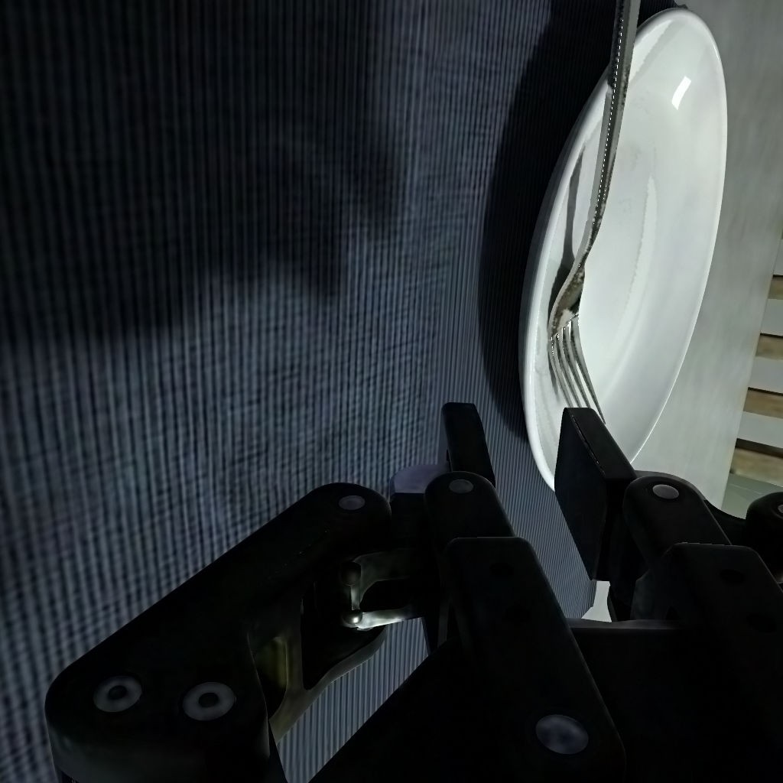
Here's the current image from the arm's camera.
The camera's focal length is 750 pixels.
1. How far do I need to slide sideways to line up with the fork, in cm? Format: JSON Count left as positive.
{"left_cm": -4.2}
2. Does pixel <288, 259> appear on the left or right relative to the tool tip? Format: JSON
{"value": "left"}
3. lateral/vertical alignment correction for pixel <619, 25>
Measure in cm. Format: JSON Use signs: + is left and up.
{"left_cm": -4.1, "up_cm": 9.4}
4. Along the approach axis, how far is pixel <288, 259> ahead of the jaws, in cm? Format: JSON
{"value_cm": 2.6}
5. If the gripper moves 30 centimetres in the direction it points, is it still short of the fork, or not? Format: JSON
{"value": false}
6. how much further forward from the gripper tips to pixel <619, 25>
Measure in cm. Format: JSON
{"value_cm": 9.4}
